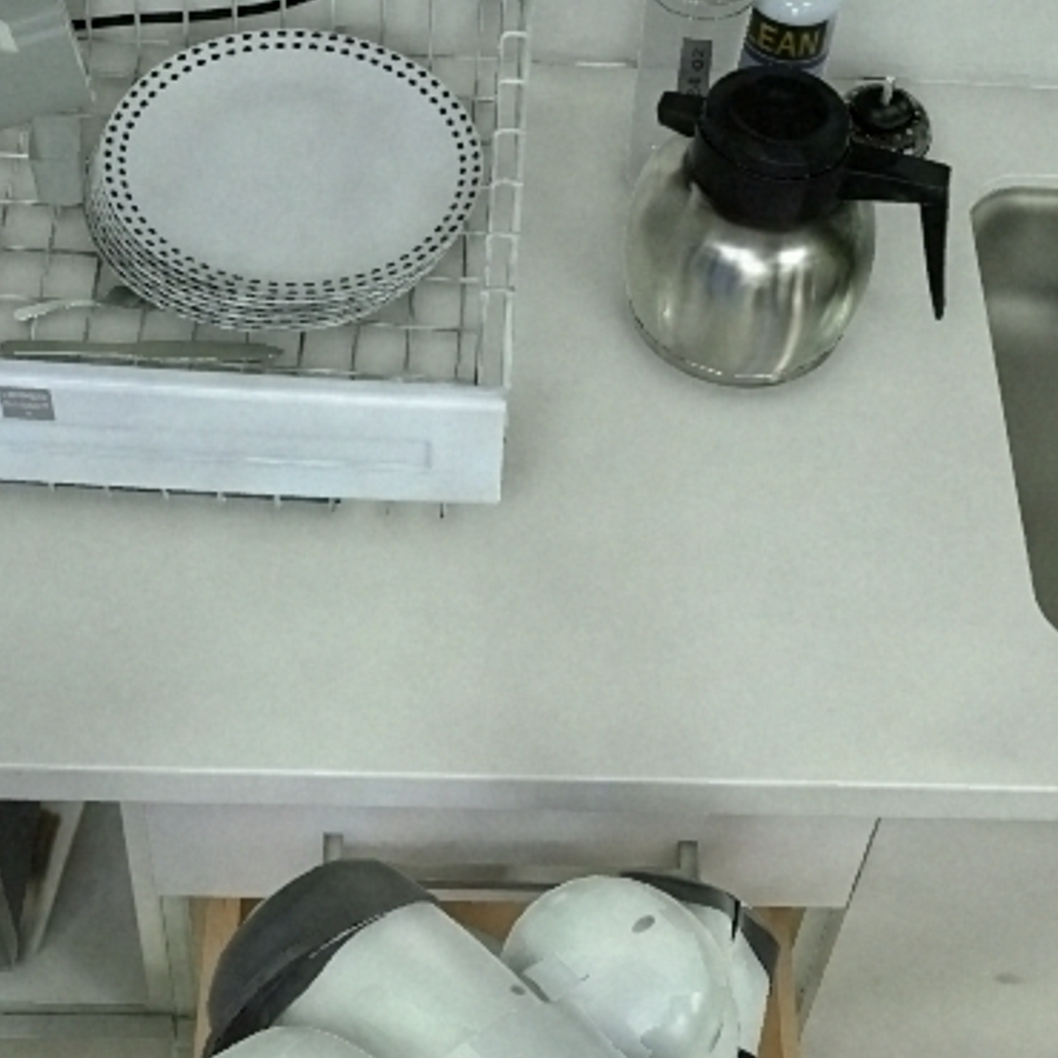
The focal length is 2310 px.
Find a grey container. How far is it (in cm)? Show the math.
Position in the image: (61, 181)
Edge pixels: (57, 114), (57, 205)
Span in pixels = 205 - 114 = 91 px
Physical span: about 6.2 cm
Distance = focal length * physical span / span in pixels = 2310 * 6.2 / 91 = 157.4 cm
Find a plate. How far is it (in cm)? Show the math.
Position in the image: (321, 167)
Edge pixels: (100, 162), (482, 162)
Span in pixels = 482 - 100 = 382 px
Physical span: about 25.8 cm
Distance = focal length * physical span / span in pixels = 2310 * 25.8 / 382 = 156.0 cm
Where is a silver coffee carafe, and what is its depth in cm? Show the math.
Position in the image: (724, 275)
Edge pixels: (626, 224), (946, 285)
Span in pixels = sqrt((946 - 626)^2 + (285 - 224)^2) = 326 px
Physical span: about 21.4 cm
Distance = focal length * physical span / span in pixels = 2310 * 21.4 / 326 = 151.6 cm
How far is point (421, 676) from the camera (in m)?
1.394
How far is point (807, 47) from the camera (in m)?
1.577
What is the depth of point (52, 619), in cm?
139.6
